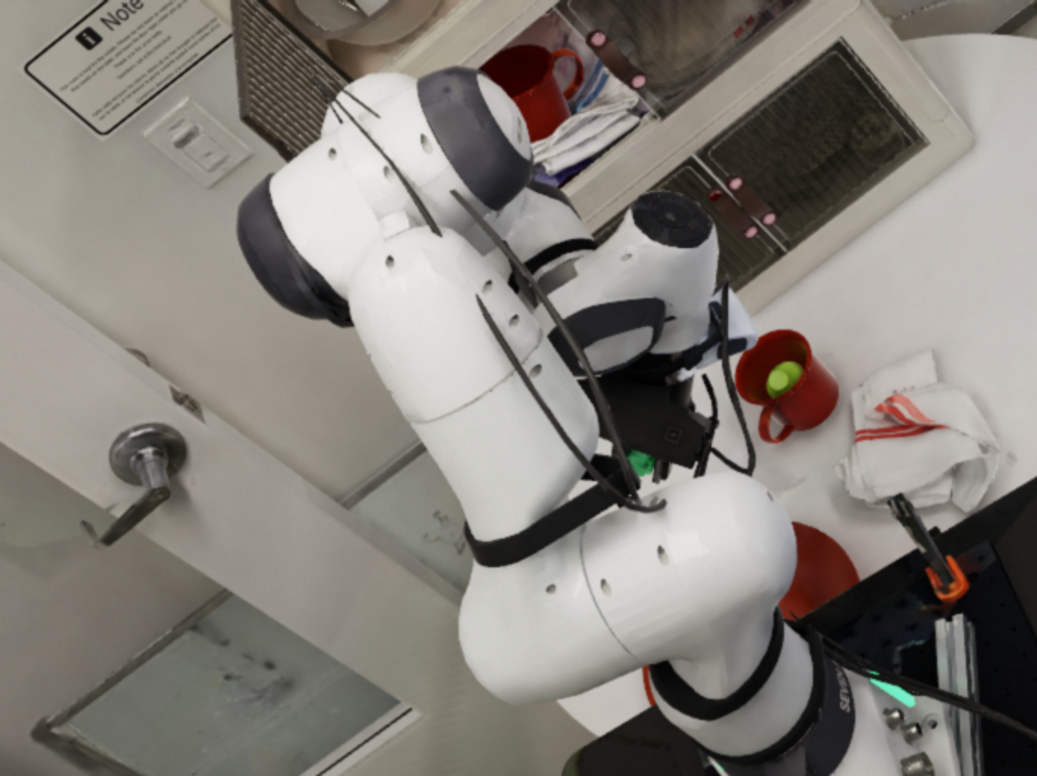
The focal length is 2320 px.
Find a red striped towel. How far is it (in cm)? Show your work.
Position in the image: (925, 465)
Opposite edges: (846, 488), (976, 407)
Span in pixels = sqrt((976 - 846)^2 + (488 - 407)^2) = 153 px
Actual span: about 15.5 cm
Depth = focal length * actual span / span in pixels = 2320 * 15.5 / 153 = 235.0 cm
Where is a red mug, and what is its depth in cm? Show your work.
Position in the image: (795, 410)
Opposite edges: (761, 335), (808, 429)
Span in pixels = sqrt((808 - 761)^2 + (429 - 335)^2) = 105 px
Actual span: about 11.3 cm
Depth = focal length * actual span / span in pixels = 2320 * 11.3 / 105 = 249.7 cm
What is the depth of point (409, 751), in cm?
328.5
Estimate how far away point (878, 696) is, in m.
1.78
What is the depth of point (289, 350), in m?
2.93
